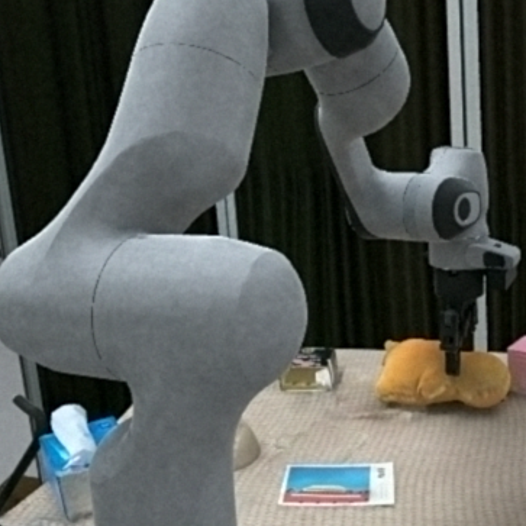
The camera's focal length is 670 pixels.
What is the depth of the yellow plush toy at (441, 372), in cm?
102.9
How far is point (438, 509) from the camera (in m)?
0.81
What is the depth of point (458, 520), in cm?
78.1
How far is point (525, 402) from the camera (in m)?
1.06
